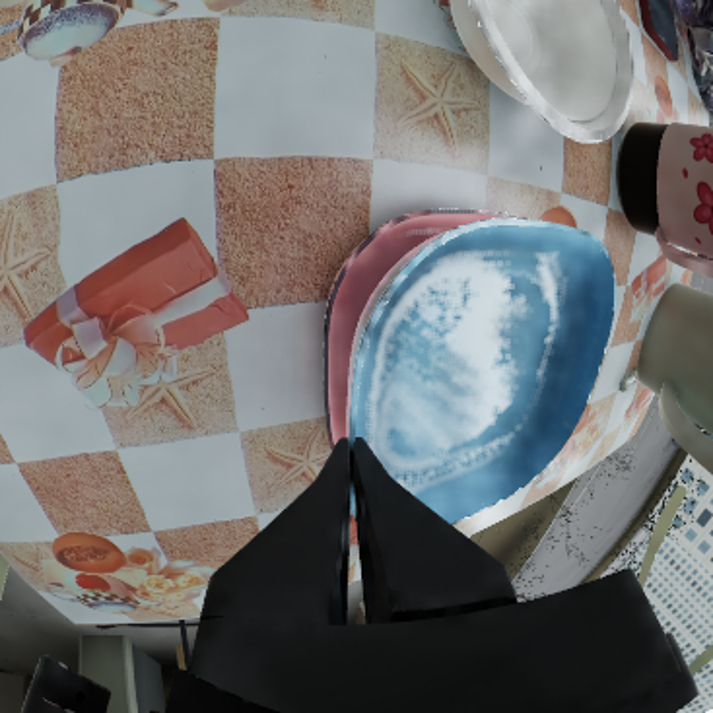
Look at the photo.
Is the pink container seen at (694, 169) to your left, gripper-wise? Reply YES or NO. NO
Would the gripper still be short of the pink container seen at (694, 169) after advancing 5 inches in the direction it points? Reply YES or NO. NO
